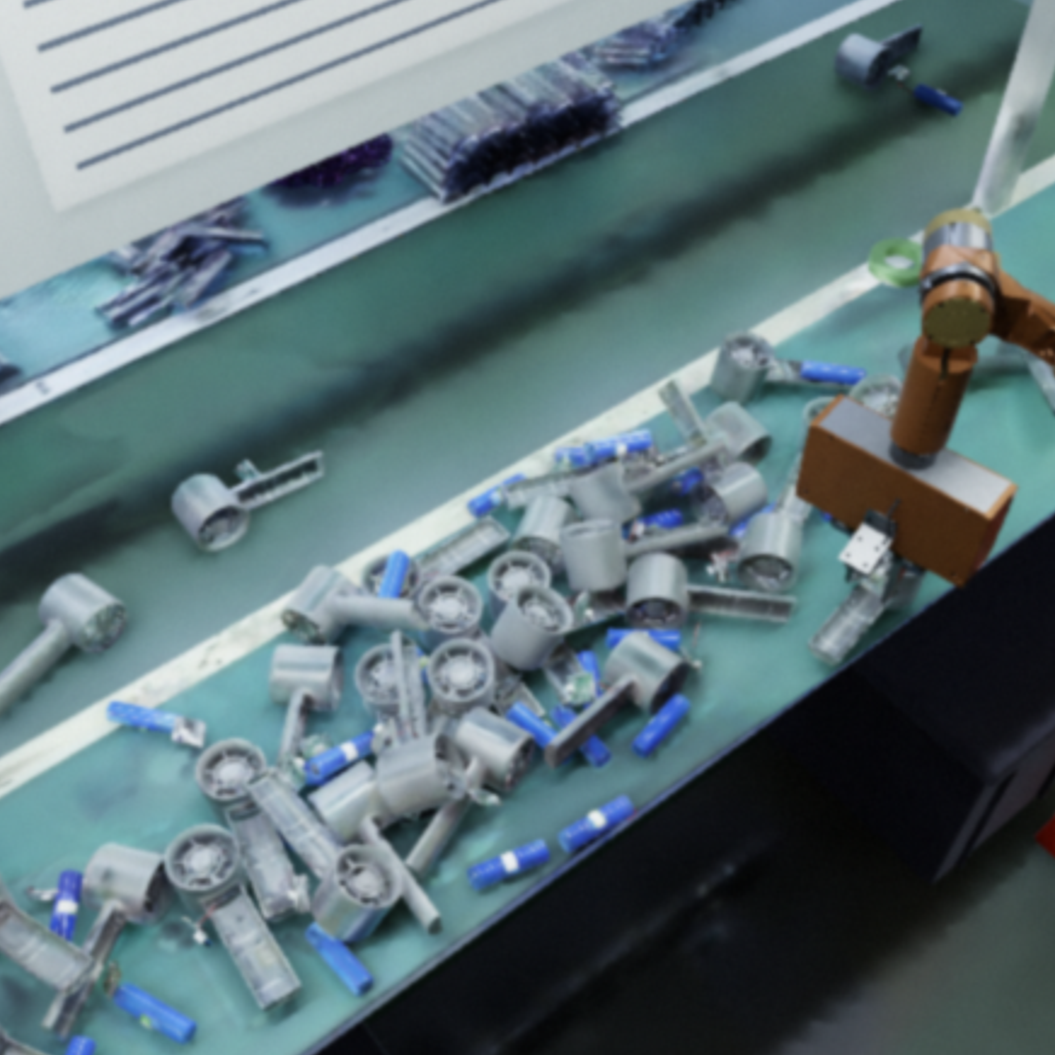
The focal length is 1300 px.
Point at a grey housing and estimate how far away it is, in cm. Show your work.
Pixel: (216, 872)
Endpoints: (186, 827), (276, 1006)
Span in pixels = √((276 - 186)² + (1006 - 827)²) = 200 px
True span ≈ 15.1 cm
Distance from the camera = focal length × true span / span in pixels = 1300 × 15.1 / 200 = 98.2 cm
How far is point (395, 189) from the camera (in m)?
1.528
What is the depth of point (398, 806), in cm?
97.8
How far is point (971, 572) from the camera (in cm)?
100.2
